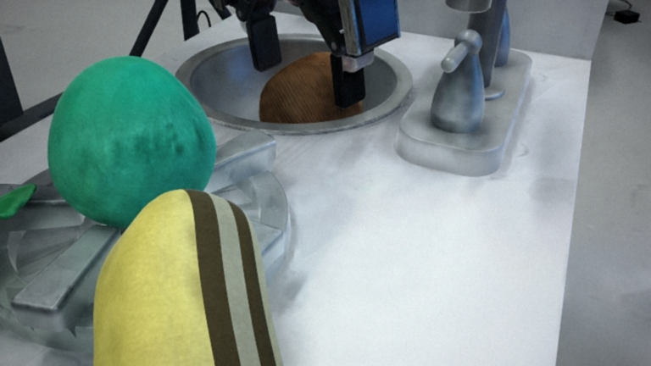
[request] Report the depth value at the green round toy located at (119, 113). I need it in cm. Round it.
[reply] 20 centimetres.
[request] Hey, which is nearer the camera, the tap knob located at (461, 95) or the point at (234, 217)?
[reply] The point at (234, 217).
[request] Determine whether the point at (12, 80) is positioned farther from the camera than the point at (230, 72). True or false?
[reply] True.
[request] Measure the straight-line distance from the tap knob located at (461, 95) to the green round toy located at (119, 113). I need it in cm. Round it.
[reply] 17 centimetres.
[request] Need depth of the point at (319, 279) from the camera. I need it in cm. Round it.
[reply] 24 centimetres.
